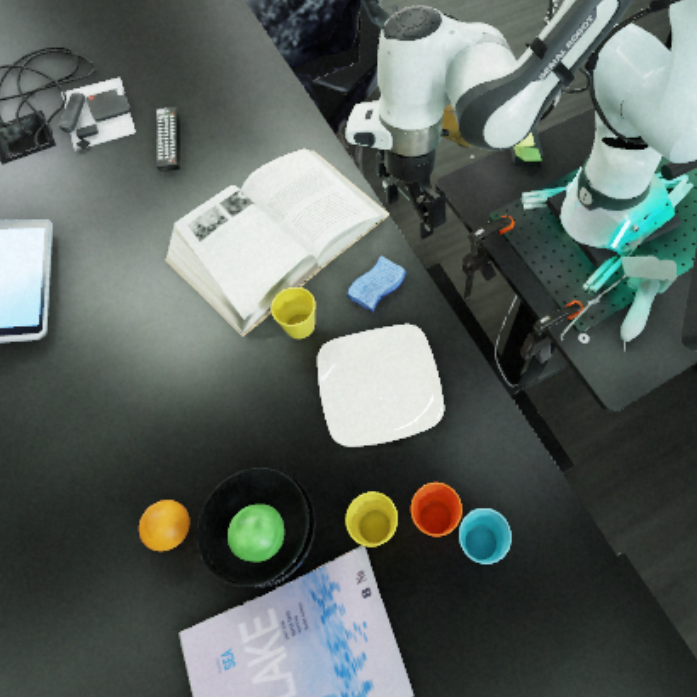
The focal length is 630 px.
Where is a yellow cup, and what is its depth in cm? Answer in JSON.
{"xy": [364, 529], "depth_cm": 102.2}
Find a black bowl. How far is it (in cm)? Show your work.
Position in the image: (247, 572)
Edge pixels: (197, 527), (309, 527)
Size in pixels = 309 - 197 = 112 px
Actual size ≈ 16.5 cm
Distance = focal length · actual size / size in pixels = 630 · 16.5 / 112 = 92.8 cm
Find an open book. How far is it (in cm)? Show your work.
Position in the image: (266, 252)
Edge pixels: (196, 290), (339, 171)
Size in pixels = √((339 - 196)² + (290 - 171)²) = 186 px
Actual size ≈ 38.2 cm
Distance = focal length · actual size / size in pixels = 630 · 38.2 / 186 = 129.4 cm
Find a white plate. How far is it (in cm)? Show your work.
Position in the image: (359, 373)
Edge pixels: (321, 397), (438, 374)
Size in pixels = √((438 - 321)² + (397 - 374)²) = 119 px
Actual size ≈ 21.2 cm
Distance = focal length · actual size / size in pixels = 630 · 21.2 / 119 = 112.2 cm
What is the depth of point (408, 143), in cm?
84.7
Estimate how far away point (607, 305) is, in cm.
119.4
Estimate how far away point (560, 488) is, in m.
1.060
